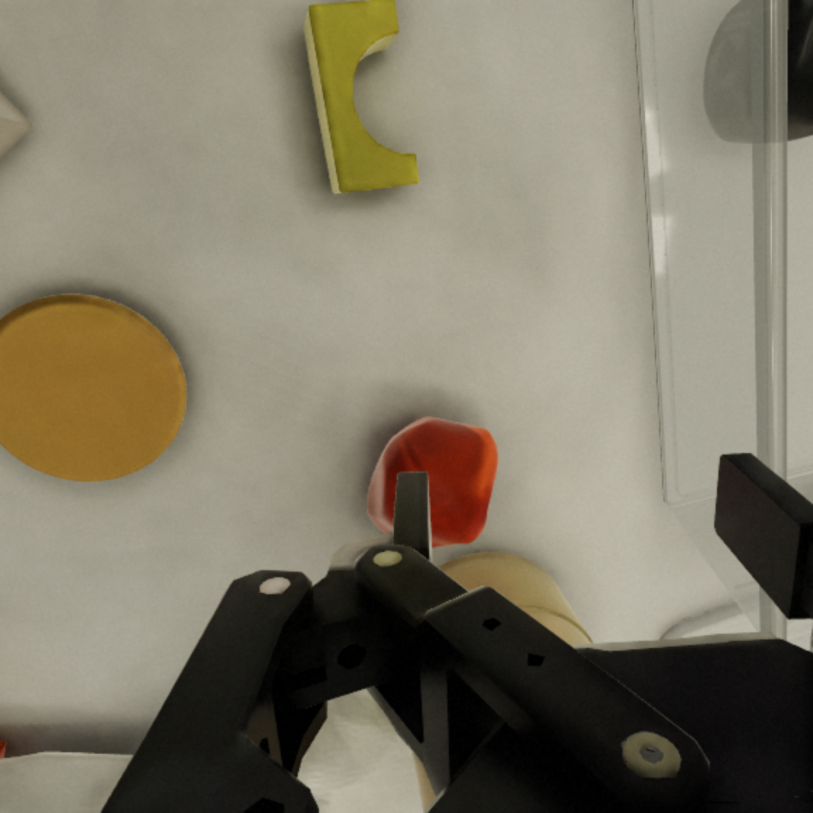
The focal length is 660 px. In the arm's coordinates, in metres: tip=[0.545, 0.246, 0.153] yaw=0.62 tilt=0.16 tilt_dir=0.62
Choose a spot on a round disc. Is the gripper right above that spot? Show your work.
Round disc: pixel (119, 401)
Going straight down, the gripper lands at: (455, 361)
Gap right in the picture ~ -0.136 m
Gap up in the picture ~ 0.002 m
Picture right, in the arm's axes = (cos(yaw), sin(yaw)) = (cos(0.62), sin(0.62)) = (0.814, 0.581)
Picture up, in the arm's axes = (-sin(yaw), cos(yaw)) = (-0.581, 0.814)
Move = gap right * picture right + gap up * picture up = -0.136 * (0.814, 0.581) + 0.002 * (-0.581, 0.814) = (-0.112, -0.077) m
Goal = tip + move = (0.545, 0.246) + (-0.112, -0.077) = (0.433, 0.169) m
Length of the move = sqrt((-0.112)**2 + (-0.077)**2) = 0.136 m
Lined up (within 0.02 m)? 0.136 >= 0.02, so no
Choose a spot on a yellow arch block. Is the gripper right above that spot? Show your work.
Yellow arch block: pixel (346, 41)
Going straight down, the gripper lands at: (455, 361)
Gap right in the picture ~ -0.039 m
Gap up in the picture ~ 0.123 m
Picture right, in the arm's axes = (cos(yaw), sin(yaw)) = (cos(0.62), sin(0.62)) = (0.814, 0.581)
Picture up, in the arm's axes = (-sin(yaw), cos(yaw)) = (-0.581, 0.814)
Move = gap right * picture right + gap up * picture up = -0.039 * (0.814, 0.581) + 0.123 * (-0.581, 0.814) = (-0.103, 0.077) m
Goal = tip + move = (0.545, 0.246) + (-0.103, 0.077) = (0.442, 0.323) m
Length of the move = sqrt((-0.103)**2 + 0.077**2) = 0.129 m
Lined up (within 0.02 m)? 0.129 >= 0.02, so no
